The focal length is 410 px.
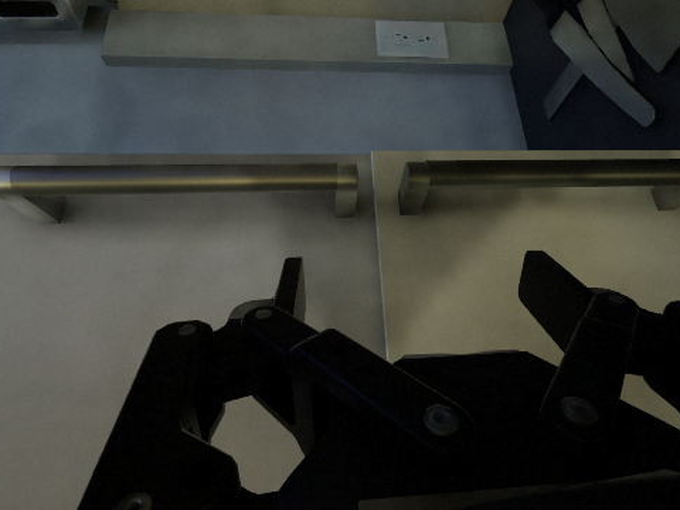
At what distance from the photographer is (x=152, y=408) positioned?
8.2 centimetres

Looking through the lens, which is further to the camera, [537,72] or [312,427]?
[537,72]

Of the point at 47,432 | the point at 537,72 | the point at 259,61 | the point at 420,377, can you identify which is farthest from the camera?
the point at 259,61

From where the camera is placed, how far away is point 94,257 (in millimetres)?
224

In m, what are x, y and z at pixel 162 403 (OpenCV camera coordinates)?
(-0.035, 0.029, 0.083)

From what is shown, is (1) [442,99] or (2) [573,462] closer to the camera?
(2) [573,462]

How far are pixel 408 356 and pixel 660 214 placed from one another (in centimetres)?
22.7

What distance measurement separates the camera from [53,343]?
0.207 m

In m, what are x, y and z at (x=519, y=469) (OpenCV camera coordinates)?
(0.031, 0.037, 0.068)

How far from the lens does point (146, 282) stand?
0.719 ft

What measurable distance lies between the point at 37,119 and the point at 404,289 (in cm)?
68.3

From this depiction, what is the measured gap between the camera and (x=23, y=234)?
0.750 ft

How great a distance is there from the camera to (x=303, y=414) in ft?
0.321

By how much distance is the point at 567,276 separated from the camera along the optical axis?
13.1 cm

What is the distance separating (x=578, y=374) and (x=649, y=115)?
42.2 centimetres

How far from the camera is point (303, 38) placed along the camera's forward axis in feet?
2.264

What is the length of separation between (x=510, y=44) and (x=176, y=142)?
58.0 cm

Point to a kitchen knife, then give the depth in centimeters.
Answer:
(587, 50), 46.8 centimeters
